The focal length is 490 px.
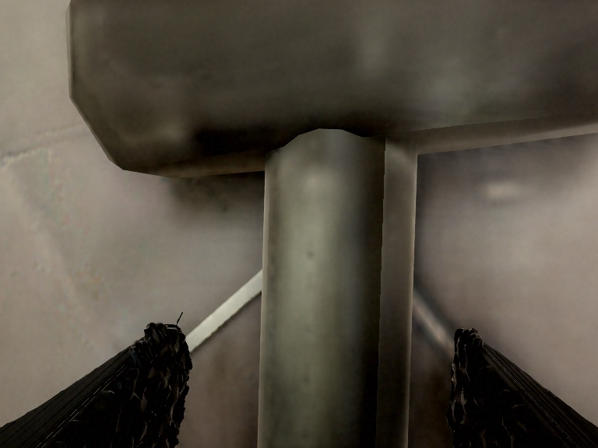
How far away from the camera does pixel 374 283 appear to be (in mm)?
79

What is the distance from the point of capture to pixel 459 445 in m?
0.09

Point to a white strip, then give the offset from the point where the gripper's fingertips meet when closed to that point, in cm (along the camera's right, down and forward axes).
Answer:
(195, 334), offset (-2.9, 0.1, 2.3)

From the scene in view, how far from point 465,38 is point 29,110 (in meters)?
0.13

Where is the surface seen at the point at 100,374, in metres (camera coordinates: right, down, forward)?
(-0.029, 0.022, 0.073)

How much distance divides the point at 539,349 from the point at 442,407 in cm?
2.4

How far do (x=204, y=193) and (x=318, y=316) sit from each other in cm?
5.7

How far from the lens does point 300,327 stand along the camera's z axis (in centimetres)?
8.0

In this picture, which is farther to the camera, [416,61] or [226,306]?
[226,306]

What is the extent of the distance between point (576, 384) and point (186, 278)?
9.1 centimetres

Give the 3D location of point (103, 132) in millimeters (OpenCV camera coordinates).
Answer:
(-36, -17, 91)

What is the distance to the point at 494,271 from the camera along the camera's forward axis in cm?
10.0

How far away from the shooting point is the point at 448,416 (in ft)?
0.31

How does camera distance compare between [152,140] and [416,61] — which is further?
[152,140]

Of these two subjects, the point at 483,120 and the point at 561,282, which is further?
the point at 561,282

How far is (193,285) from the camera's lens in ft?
0.41

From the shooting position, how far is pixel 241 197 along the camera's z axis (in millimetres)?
120

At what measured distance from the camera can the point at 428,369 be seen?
10.5 cm
